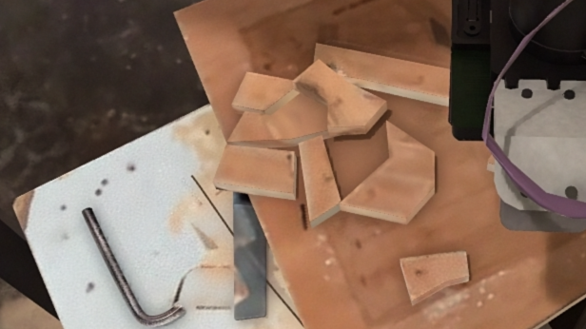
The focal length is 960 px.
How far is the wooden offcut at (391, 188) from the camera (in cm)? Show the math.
Actual size ≈ 6.1 cm
Edge pixels: (376, 217), (419, 141)
Size in the image = √((419 − 376)² + (217 − 141)²) = 87 px
Depth = focal length × actual size ÷ size in the image = 960 × 6.1 ÷ 87 = 67.3 cm
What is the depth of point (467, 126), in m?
0.47
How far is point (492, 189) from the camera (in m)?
0.67
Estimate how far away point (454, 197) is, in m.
0.66
